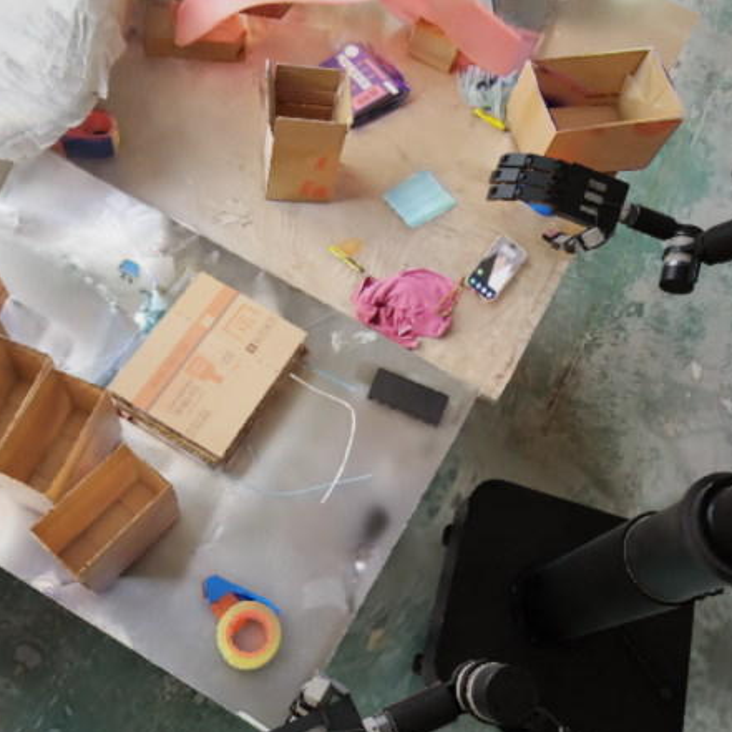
Check whether the distance from the camera to the pink foam sheet at [482, 24] exceeds 100 centimetres.
Yes
Please tell me the depth of the phone at [508, 256] as seen from the camera. Round it. Spell it out.
One hundred ninety-four centimetres
The pink cloth at [400, 307] — depth? Round it. Spell it out.
One hundred eighty-two centimetres
Measure how far the tall open carton at [321, 125] and the phone at [508, 256] are from each other. Round it. Spell it out.
Fifty-six centimetres
How far away does the tall open carton at [321, 125] sit from the point where this was shot? Round it. Spell it out.
One hundred sixty-seven centimetres
What's the length of the vector from the pink foam sheet at [482, 24] to point [236, 145]? Round it. Spell it out.
Seventy-three centimetres
